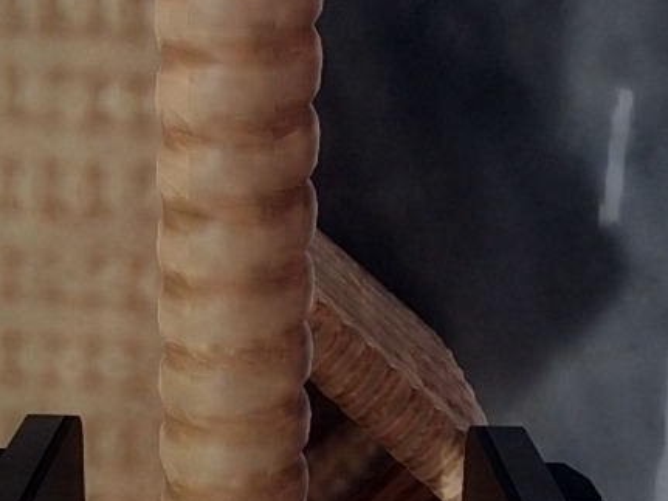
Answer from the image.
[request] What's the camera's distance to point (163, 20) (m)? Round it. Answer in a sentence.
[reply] Relative to the camera, point (163, 20) sits at a depth of 0.10m.
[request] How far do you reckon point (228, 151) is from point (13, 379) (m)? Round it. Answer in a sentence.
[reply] The estimated distance from point (13, 379) to point (228, 151) is 0.15m.
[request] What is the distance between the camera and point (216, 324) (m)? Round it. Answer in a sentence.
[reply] Looking through the camera, point (216, 324) is about 0.10m away.
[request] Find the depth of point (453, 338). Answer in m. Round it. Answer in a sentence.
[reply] The camera is separated from point (453, 338) by 0.37m.
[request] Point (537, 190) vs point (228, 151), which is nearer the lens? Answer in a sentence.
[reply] Out of point (537, 190) and point (228, 151), closest to the camera is point (228, 151).
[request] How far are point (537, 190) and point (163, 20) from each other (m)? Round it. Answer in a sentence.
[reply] The estimated distance from point (163, 20) to point (537, 190) is 0.27m.
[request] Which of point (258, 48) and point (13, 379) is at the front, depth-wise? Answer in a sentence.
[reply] Of point (258, 48) and point (13, 379), nearest the camera position is point (258, 48).
